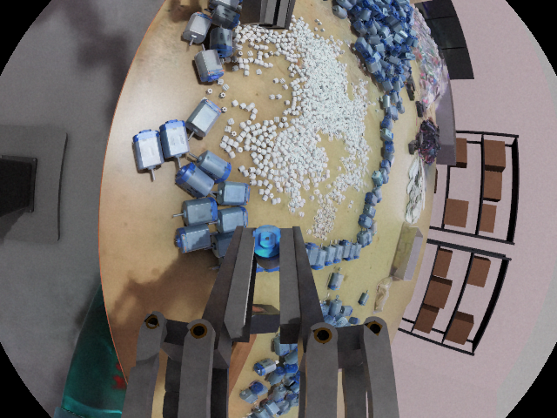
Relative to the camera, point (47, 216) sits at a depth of 43.6 cm.
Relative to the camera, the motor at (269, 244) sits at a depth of 11.0 cm.
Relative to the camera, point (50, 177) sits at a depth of 43.4 cm.
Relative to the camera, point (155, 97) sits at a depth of 12.5 cm.
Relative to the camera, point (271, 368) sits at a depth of 22.4 cm.
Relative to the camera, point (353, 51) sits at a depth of 28.4 cm.
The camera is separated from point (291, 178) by 22.0 cm.
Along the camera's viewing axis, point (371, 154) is 34.5 cm out.
